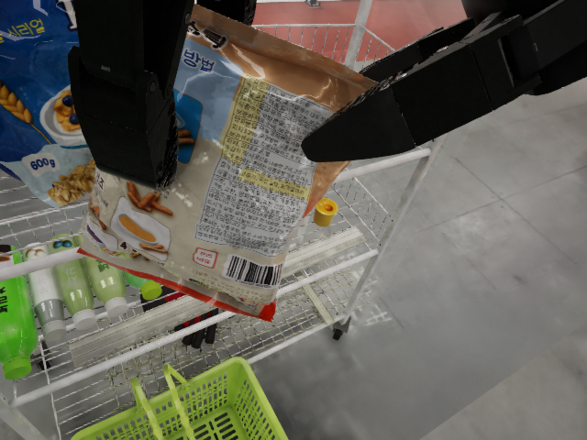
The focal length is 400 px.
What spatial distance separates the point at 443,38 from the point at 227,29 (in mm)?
130

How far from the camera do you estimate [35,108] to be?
0.387m

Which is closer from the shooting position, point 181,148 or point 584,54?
point 584,54

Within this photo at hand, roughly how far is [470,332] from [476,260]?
30.2 cm

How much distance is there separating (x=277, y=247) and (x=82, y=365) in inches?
19.78

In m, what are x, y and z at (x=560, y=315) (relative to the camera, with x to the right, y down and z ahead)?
(0.870, 0.312, 1.309)

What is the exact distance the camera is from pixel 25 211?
1224 mm

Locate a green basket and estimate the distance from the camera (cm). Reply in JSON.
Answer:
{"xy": [234, 367], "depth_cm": 84.7}

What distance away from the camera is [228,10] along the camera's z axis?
21.2cm

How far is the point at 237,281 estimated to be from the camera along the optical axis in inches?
10.17

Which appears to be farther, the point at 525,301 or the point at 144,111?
the point at 525,301

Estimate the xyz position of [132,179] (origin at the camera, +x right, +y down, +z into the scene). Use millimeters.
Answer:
(-68, -17, 171)

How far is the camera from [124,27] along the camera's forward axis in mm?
116

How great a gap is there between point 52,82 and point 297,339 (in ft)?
2.504

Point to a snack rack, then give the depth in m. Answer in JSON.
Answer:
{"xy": [343, 326], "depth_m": 1.078}

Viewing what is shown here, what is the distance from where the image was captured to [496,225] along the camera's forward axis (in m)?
1.555

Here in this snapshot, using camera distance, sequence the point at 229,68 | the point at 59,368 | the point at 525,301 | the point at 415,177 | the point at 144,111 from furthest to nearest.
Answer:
the point at 525,301 → the point at 59,368 → the point at 415,177 → the point at 229,68 → the point at 144,111

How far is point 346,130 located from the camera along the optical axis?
0.170 m

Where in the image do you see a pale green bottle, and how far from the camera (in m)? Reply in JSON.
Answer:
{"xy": [81, 288], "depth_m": 0.635}

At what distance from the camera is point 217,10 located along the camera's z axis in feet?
0.701
